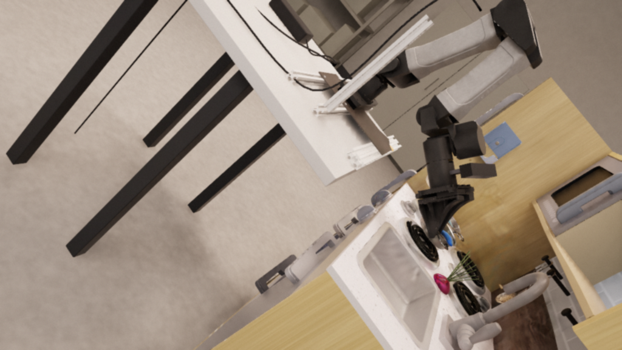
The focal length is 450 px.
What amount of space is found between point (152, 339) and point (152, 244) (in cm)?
27.8

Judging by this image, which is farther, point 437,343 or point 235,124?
point 235,124

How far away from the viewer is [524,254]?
1195 millimetres

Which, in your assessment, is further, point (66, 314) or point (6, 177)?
point (6, 177)

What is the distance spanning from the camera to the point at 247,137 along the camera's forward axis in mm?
2093

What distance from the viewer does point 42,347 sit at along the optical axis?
2.854 ft

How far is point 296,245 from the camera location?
6.002ft

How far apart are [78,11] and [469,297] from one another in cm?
165.5

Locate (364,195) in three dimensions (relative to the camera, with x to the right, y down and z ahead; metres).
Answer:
(0.338, 0.129, 2.836)

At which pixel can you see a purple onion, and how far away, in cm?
[444, 284], 93.0 cm

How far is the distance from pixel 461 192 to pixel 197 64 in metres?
1.630

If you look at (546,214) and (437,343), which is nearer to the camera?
(437,343)

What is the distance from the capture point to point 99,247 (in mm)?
1107

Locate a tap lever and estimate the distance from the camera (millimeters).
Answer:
(479,335), 732 millimeters

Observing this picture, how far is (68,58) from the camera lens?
1.457m

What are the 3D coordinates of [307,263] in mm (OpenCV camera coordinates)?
(-8, 170, 859)

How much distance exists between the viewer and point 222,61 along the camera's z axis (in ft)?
4.389

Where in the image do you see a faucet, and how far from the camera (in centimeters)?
(522, 282), 81.5 centimeters

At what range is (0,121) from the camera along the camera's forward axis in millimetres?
1112

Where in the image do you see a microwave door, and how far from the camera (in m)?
(559, 212), 0.885 m

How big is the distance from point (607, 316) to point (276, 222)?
138.5 cm
